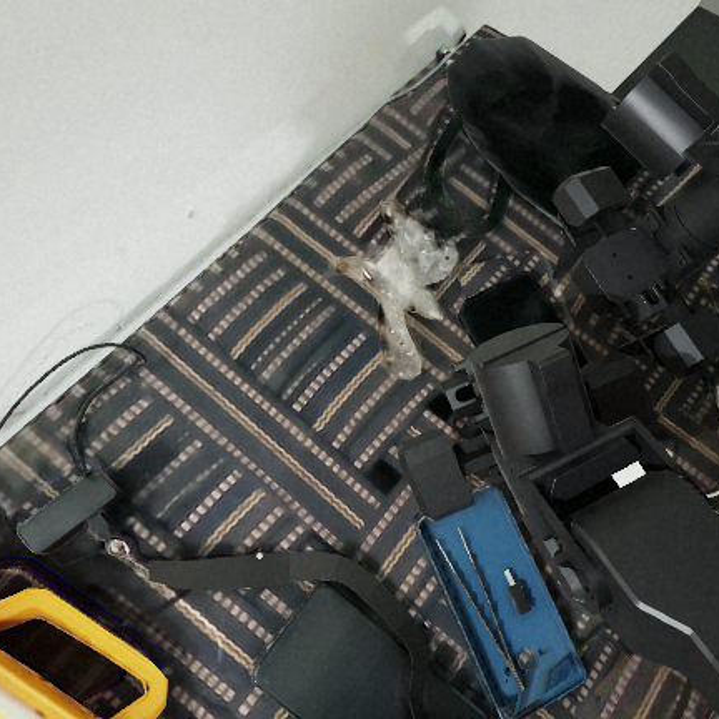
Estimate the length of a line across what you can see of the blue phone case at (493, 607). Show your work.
True size ≈ 7.9 cm
Endpoints: (459, 624), (544, 584)
Size in the image = √((544 - 459)² + (624 - 584)²) = 94 px
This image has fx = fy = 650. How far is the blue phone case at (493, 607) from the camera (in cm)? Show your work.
Depth = focal length × true size / size in the image = 650 × 7.9 / 94 = 54.6 cm
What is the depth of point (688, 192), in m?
0.461
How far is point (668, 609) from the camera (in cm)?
27.9
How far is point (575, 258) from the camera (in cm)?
59.2
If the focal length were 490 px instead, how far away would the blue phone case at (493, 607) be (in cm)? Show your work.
Depth = focal length × true size / size in the image = 490 × 7.9 / 94 = 41.2 cm
